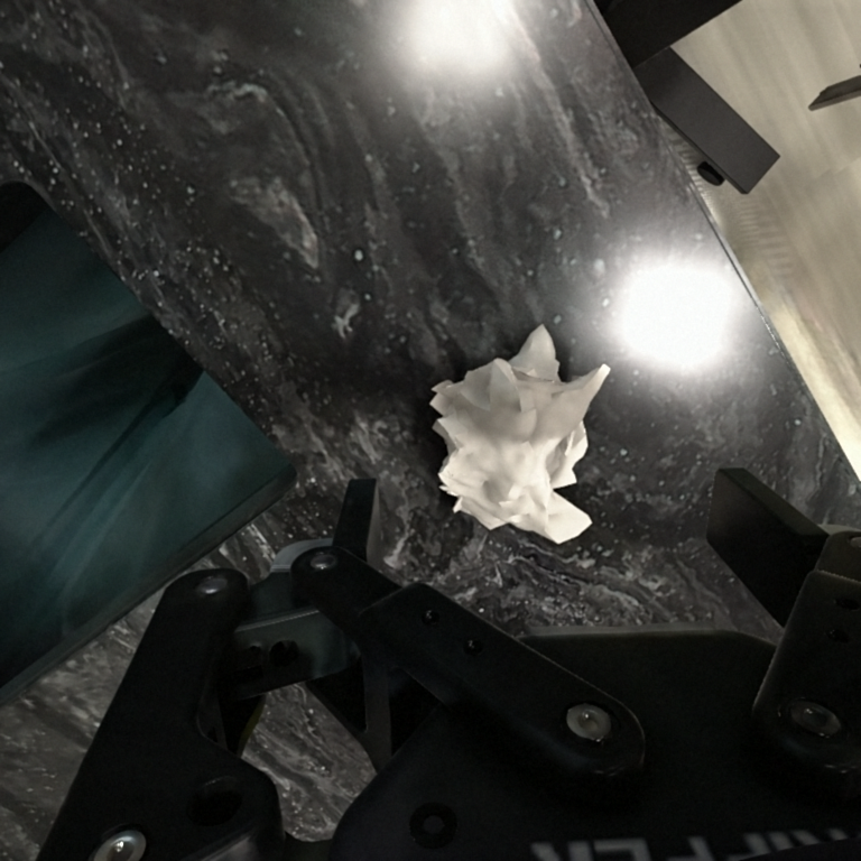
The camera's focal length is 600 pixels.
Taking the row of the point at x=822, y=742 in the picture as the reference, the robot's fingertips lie above it.
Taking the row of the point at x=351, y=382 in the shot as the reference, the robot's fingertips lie below it.
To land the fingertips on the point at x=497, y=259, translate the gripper 0 centimetres to the left, 6 centimetres up and 7 centimetres forward.
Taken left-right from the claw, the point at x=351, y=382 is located 6 centimetres to the left.
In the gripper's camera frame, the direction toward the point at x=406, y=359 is up.
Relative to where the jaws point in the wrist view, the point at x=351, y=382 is 1 centimetre up.
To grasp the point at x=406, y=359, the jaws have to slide left.
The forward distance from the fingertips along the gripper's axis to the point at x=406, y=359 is 7 centimetres.
